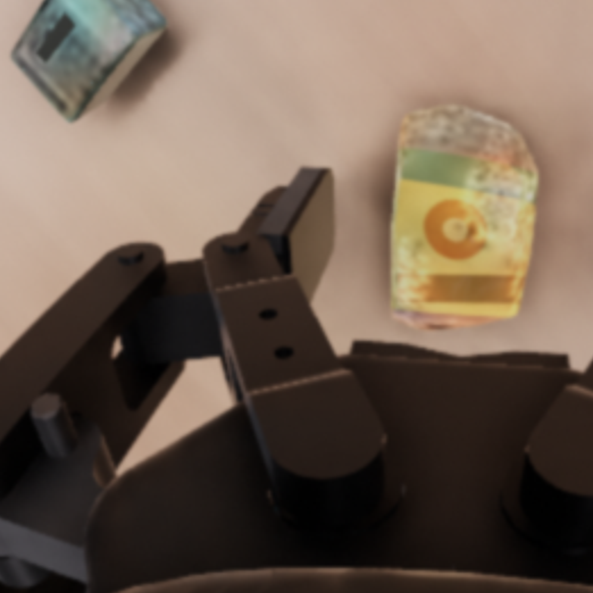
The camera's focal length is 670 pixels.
[request] How much distance separates the camera from the small yellow wrapped candy at <487, 180>?
[reply] 15.4 centimetres.
[request] How much distance separates the camera from the point at <266, 512>?
[reply] 7.0 centimetres.
[request] How much distance separates the camera from the point at <335, 362>?
[reply] 8.1 centimetres.
[request] How much distance separates the camera from the point at <76, 507>?
[reply] 8.0 centimetres.
[request] How much distance separates the camera from the point at <46, 378>?
[reply] 9.1 centimetres.
[request] How much distance separates the camera from the point at <144, 39>?
[reply] 15.4 centimetres.
[request] How far do you reckon the small yellow wrapped candy at <487, 180> is from the point at <130, 119>?
[reply] 10.0 centimetres.
[request] Report the depth value at the point at <130, 119>.
[reply] 18.2 centimetres.
